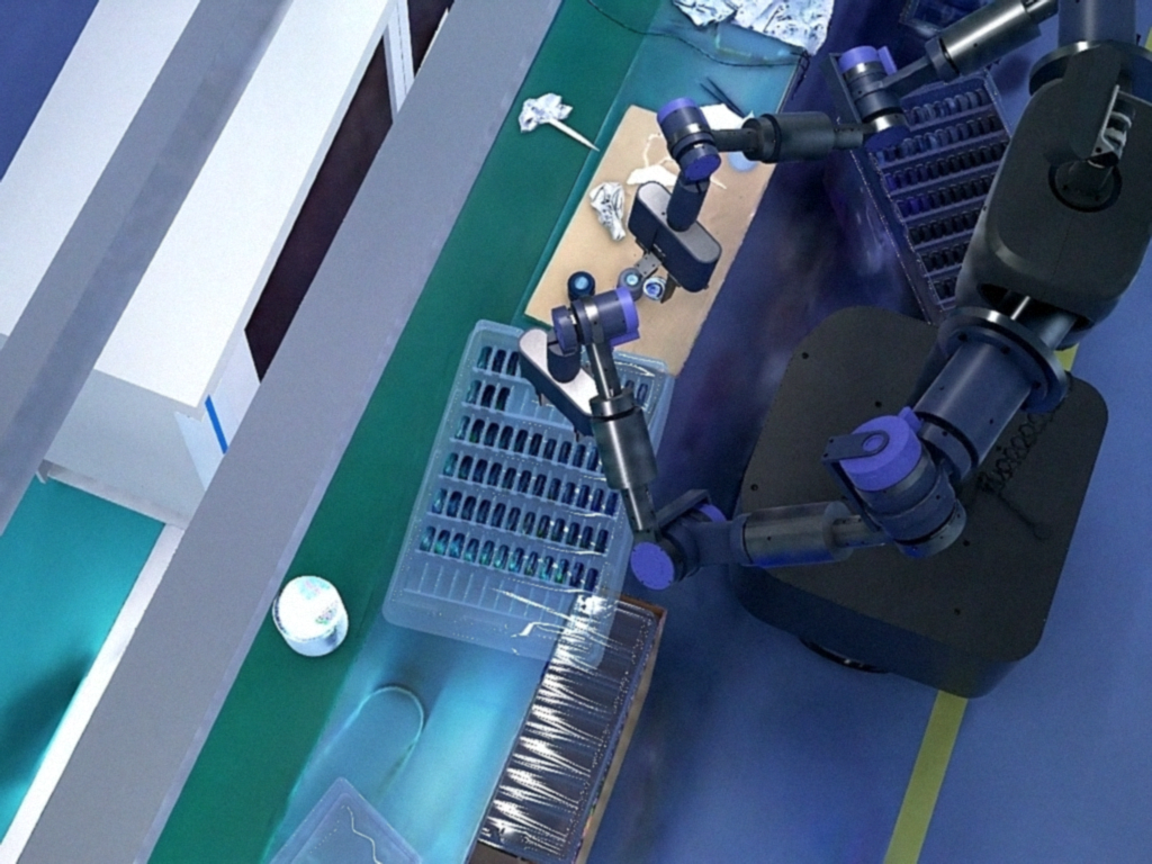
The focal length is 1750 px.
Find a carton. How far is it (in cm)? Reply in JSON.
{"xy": [651, 659], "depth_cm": 300.5}
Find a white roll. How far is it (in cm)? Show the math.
Pixel: (314, 626)
Opposite edges: (292, 580), (328, 652)
Span in pixels = √((328 − 292)² + (652 − 580)²) = 80 px
Physical span ≈ 12.4 cm
Distance from the camera = focal length × physical span ÷ span in pixels = 1750 × 12.4 ÷ 80 = 271.2 cm
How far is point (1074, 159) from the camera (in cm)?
200.9
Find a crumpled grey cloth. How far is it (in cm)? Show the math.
Pixel: (528, 118)
Opposite edges: (518, 119), (561, 103)
Span in pixels = √((561 − 518)² + (119 − 103)²) = 46 px
Physical span ≈ 7.7 cm
Distance from the camera = focal length × physical span ÷ span in pixels = 1750 × 7.7 ÷ 46 = 292.9 cm
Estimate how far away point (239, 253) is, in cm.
218.5
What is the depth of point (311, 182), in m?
2.259
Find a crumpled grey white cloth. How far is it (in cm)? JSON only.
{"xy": [600, 198], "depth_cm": 283.9}
